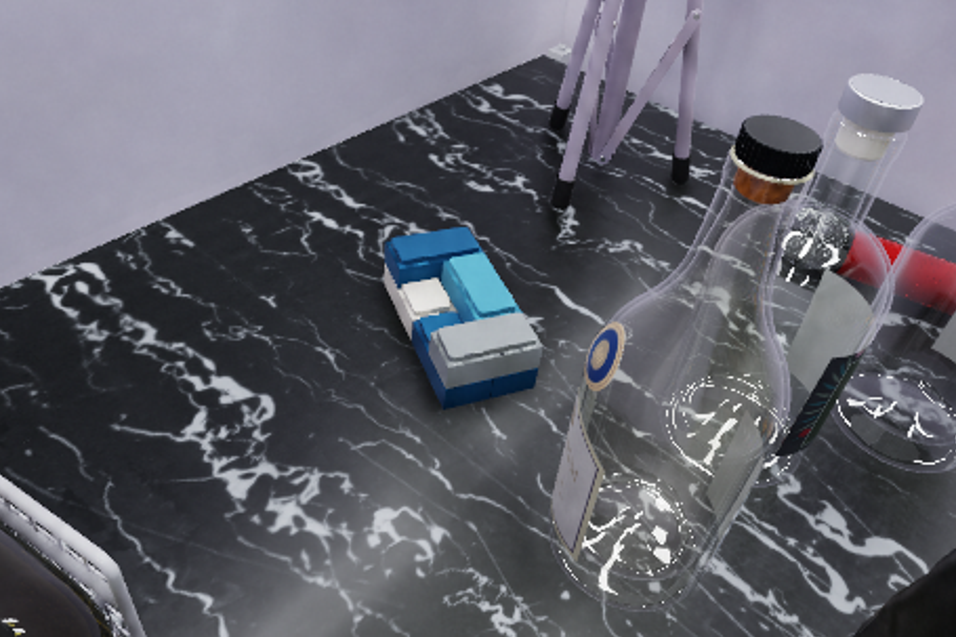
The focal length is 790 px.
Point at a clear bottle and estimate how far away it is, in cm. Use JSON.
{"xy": [683, 453], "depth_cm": 31.8}
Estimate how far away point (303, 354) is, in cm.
51.7
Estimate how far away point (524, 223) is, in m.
0.659
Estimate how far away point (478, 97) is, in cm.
83.0
